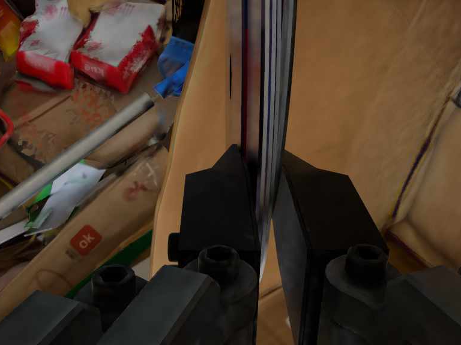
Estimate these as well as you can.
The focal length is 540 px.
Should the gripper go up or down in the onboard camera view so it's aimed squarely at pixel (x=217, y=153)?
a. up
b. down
b

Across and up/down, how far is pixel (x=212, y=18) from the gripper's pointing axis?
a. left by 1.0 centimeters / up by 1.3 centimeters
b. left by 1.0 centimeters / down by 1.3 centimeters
a

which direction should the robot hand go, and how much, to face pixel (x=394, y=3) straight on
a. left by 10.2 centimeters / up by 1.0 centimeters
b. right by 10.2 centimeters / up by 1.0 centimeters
b

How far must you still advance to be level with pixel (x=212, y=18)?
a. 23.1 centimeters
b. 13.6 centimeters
b

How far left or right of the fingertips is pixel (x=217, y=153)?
Left by 0.7 centimeters.

